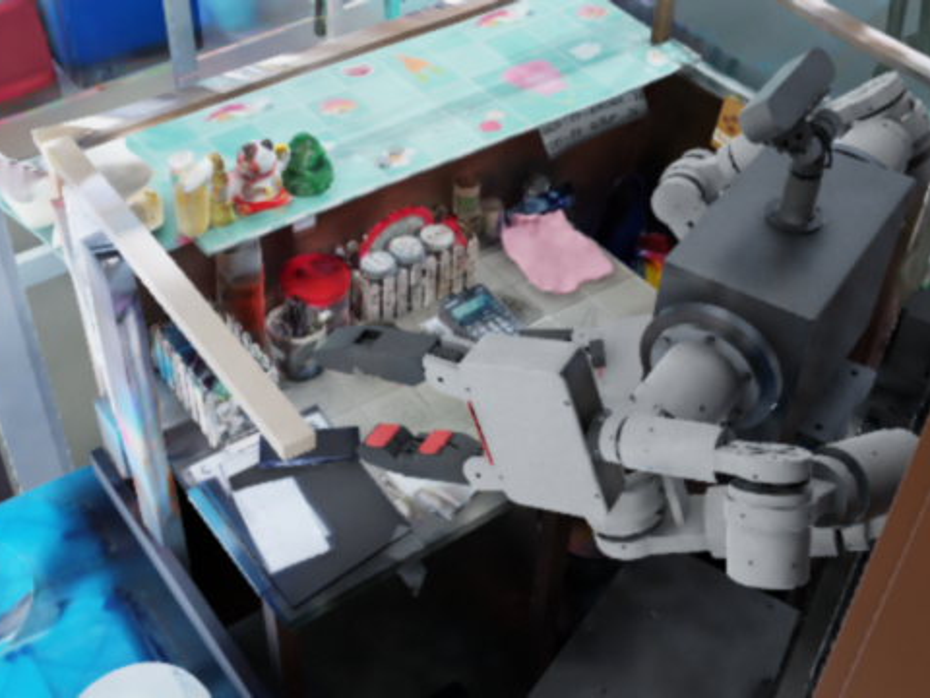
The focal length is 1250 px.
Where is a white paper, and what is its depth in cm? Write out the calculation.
Location: (281, 518)
Opposite edges: (250, 535), (309, 507)
Size in the image = √((309 − 250)² + (535 − 507)²) = 65 px
Real size ≈ 9.8 cm
Distance = focal length × real size / size in the image = 1250 × 9.8 / 65 = 188.5 cm
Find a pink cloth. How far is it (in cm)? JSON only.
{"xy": [551, 266], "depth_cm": 228.1}
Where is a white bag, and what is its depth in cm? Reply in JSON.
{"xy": [2, 169], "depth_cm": 187.6}
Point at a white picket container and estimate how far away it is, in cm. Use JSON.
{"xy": [371, 301], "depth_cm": 212.8}
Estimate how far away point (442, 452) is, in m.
1.255
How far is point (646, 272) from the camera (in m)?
2.515
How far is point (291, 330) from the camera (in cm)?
209.3
